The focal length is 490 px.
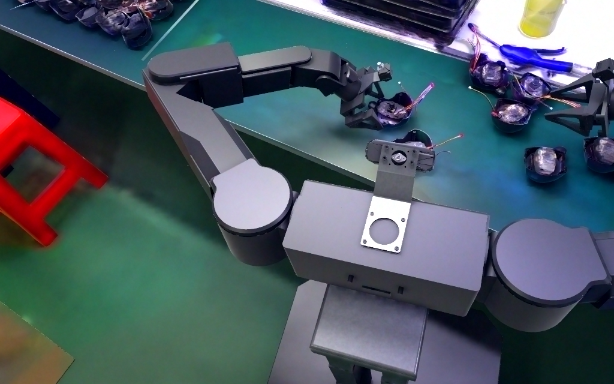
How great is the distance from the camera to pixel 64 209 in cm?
208.5

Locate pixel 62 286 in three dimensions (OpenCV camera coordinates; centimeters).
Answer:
(-95.4, 36.8, 190.4)

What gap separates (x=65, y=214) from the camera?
2070mm

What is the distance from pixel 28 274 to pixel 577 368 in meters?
2.008

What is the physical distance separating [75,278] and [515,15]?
1.766m

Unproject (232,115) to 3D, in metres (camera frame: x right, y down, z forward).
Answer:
(-0.186, -0.190, 1.215)

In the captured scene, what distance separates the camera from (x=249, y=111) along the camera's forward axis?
1.214 meters

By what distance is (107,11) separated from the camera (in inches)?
58.54

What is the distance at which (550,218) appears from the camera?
970 mm

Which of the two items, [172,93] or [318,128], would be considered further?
[318,128]

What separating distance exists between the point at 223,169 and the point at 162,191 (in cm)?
137.7

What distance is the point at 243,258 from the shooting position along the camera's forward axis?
752 mm

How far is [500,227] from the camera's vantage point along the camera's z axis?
3.200 ft

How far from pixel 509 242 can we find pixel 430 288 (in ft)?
0.383

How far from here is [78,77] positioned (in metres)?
2.475

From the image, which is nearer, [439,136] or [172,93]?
[172,93]

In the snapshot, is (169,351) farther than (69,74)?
No
